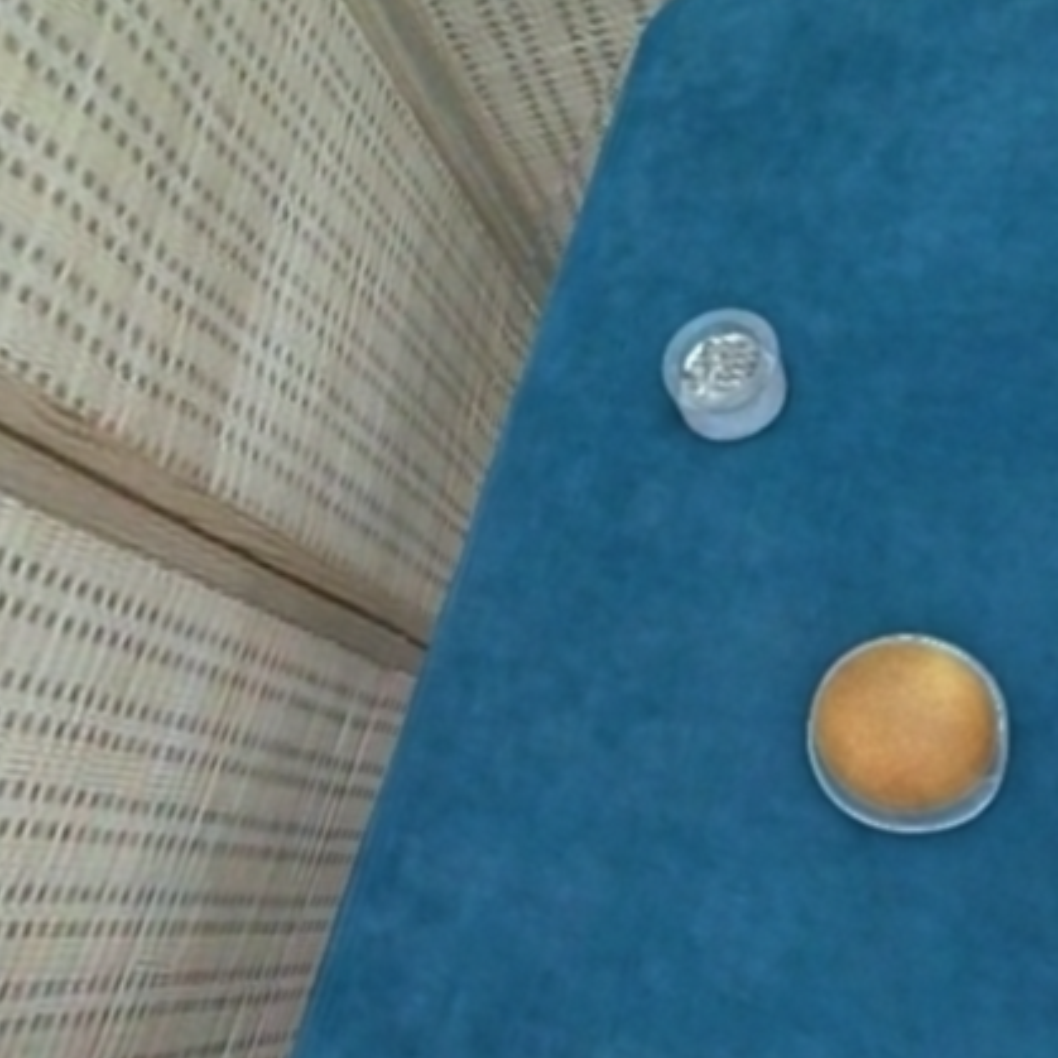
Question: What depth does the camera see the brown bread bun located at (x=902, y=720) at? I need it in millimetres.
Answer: 379 millimeters

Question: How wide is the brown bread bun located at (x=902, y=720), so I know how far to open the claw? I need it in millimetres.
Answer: 74 millimeters

